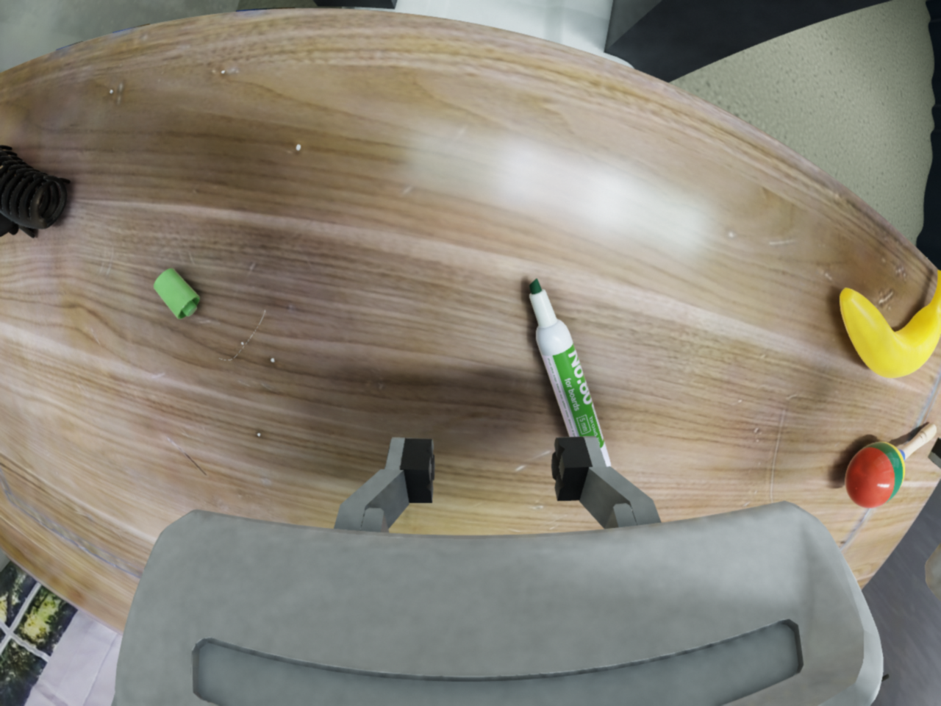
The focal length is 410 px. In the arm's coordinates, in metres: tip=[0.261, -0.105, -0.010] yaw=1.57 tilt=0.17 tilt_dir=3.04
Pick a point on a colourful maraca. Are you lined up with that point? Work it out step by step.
Colourful maraca: pixel (874, 482)
Where the gripper would land: (484, 371)
Error right in the image ≈ 0.319 m
Error up in the image ≈ -0.089 m
Image right, in the arm's axes = (cos(yaw), sin(yaw)) = (cos(1.57), sin(1.57)) = (0.001, 1.000)
Image up, in the arm's axes = (-sin(yaw), cos(yaw)) = (-1.000, 0.001)
Move = error right × image right + error up × image up = 0.319 × (0.001, 1.000) + (-0.089) × (-1.000, 0.001) = (0.089, 0.319) m
Target = tip + move = (0.261, -0.105) + (0.089, 0.319) = (0.350, 0.214) m
Distance to move = √(0.089² + 0.319²) = 0.331 m
Lined up (within 0.02 m)? 0.331 ≥ 0.02, so no
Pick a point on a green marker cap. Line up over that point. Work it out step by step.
Green marker cap: pixel (184, 300)
Where the gripper would land: (484, 371)
Error right in the image ≈ -0.157 m
Error up in the image ≈ 0.047 m
Image right, in the arm's axes = (cos(yaw), sin(yaw)) = (cos(1.57), sin(1.57)) = (0.001, 1.000)
Image up, in the arm's axes = (-sin(yaw), cos(yaw)) = (-1.000, 0.001)
Move = error right × image right + error up × image up = -0.157 × (0.001, 1.000) + 0.047 × (-1.000, 0.001) = (-0.047, -0.157) m
Target = tip + move = (0.261, -0.105) + (-0.047, -0.157) = (0.214, -0.262) m
Distance to move = √((-0.047)² + (-0.157)²) = 0.164 m
Lined up before moving (within 0.02 m)? 0.164 ≥ 0.02, so no
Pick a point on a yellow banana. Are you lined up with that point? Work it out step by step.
Yellow banana: pixel (867, 323)
Where the gripper would land: (484, 371)
Error right in the image ≈ 0.243 m
Error up in the image ≈ 0.038 m
Image right, in the arm's axes = (cos(yaw), sin(yaw)) = (cos(1.57), sin(1.57)) = (0.001, 1.000)
Image up, in the arm's axes = (-sin(yaw), cos(yaw)) = (-1.000, 0.001)
Move = error right × image right + error up × image up = 0.243 × (0.001, 1.000) + 0.038 × (-1.000, 0.001) = (-0.038, 0.243) m
Target = tip + move = (0.261, -0.105) + (-0.038, 0.243) = (0.223, 0.138) m
Distance to move = √((-0.038)² + 0.243²) = 0.246 m
Lined up (within 0.02 m)? 0.246 ≥ 0.02, so no
